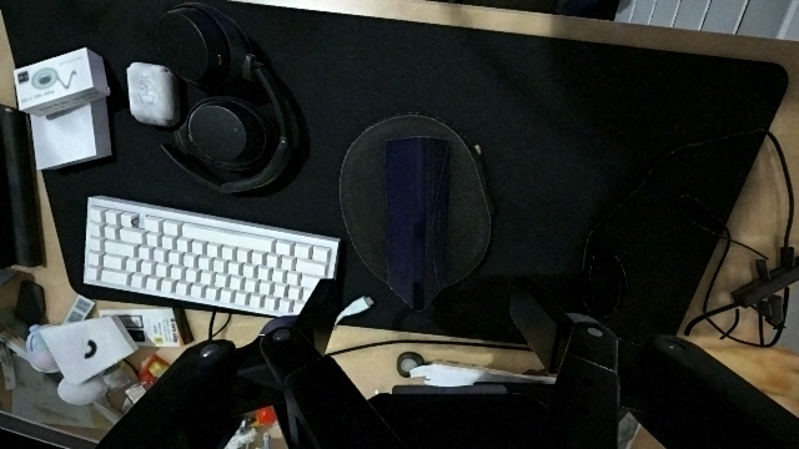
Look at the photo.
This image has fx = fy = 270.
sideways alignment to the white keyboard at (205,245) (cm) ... left: 26.2
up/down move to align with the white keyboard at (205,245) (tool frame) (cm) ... down: 4.9
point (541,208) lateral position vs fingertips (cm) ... right: 17.3
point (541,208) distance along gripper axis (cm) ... 21.3
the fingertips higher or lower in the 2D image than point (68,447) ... higher
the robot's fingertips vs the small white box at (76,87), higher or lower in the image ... lower
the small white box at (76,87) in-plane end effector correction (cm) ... left: 36.4; up: 13.4
